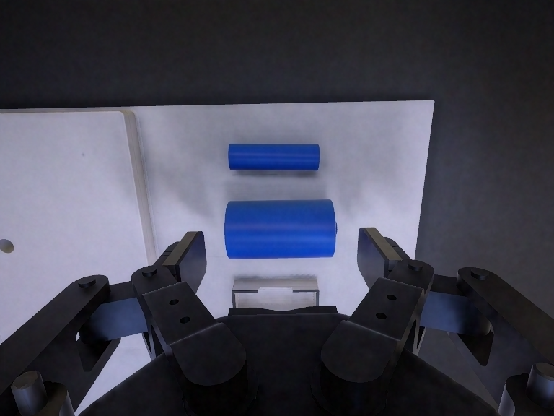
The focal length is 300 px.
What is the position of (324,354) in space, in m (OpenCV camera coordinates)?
(0.009, 0.028, 0.059)

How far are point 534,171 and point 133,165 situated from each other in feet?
0.779

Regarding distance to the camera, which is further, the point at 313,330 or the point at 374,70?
the point at 374,70

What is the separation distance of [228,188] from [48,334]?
0.118m

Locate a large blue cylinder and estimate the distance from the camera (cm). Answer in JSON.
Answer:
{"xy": [289, 239], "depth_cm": 15.7}

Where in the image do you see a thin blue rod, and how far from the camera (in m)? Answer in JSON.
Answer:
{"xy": [310, 154], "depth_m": 0.163}

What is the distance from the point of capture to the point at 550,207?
7.69 inches

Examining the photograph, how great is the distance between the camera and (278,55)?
168 mm

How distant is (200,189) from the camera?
0.603 ft

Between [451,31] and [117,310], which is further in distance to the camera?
[451,31]

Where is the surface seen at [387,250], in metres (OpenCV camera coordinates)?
(0.043, 0.017, 0.120)

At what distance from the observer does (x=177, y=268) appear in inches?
4.47

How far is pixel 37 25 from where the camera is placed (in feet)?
0.539

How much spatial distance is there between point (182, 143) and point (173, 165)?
0.014 meters

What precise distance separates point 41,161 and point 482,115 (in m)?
0.248

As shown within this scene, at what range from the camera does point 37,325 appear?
0.081 metres

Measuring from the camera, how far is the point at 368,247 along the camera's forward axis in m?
0.132

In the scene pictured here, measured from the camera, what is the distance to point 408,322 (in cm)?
7.1

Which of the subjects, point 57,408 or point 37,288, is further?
point 37,288
